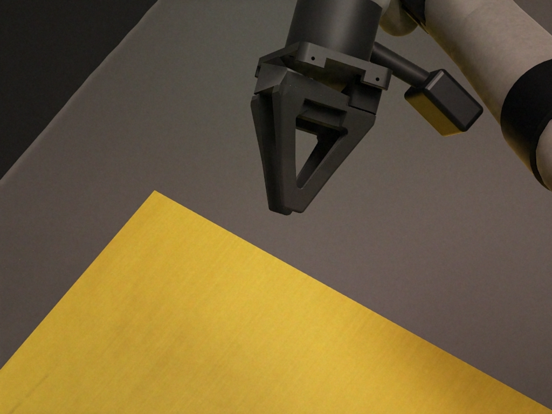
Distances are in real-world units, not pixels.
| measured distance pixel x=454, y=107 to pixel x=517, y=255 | 1.49 m |
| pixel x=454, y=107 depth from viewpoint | 1.47 m |
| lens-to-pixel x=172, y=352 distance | 2.00 m |
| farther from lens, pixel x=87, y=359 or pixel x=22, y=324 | pixel x=22, y=324 |
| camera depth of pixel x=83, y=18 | 3.02 m |
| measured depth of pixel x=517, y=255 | 2.95 m |
